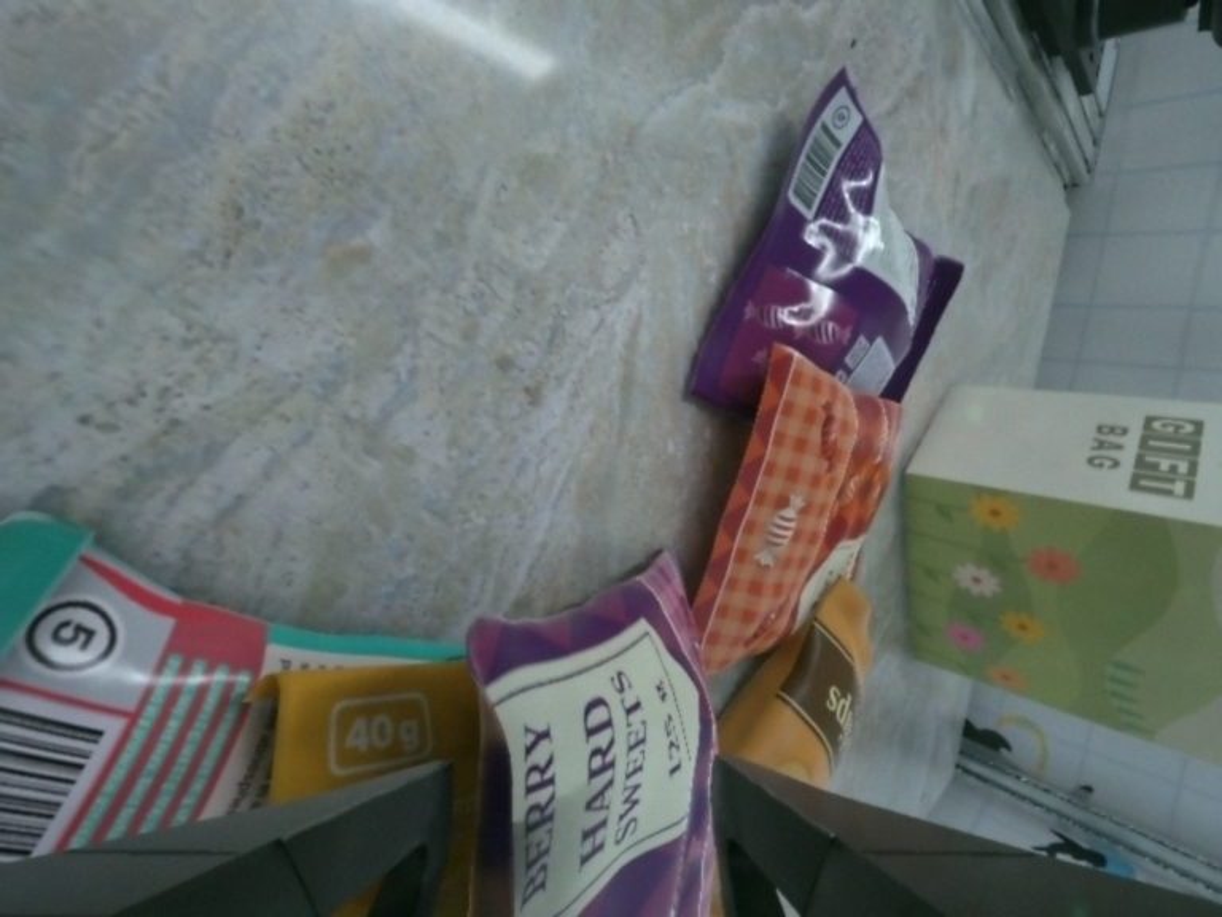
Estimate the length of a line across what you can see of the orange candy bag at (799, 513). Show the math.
Real size ≈ 12.1 cm
Edges: (756, 654), (840, 383)
Apparent size = sqrt((840 - 756)^2 + (654 - 383)^2) = 284 px
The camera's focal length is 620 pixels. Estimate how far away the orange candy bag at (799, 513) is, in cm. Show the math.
Depth = focal length * real size / apparent size = 620 * 12.1 / 284 = 26.4 cm
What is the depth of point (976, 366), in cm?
50.8
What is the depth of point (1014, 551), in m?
0.395
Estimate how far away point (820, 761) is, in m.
0.273
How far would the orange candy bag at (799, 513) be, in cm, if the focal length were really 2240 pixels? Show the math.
Depth = focal length * real size / apparent size = 2240 * 12.1 / 284 = 95.4 cm
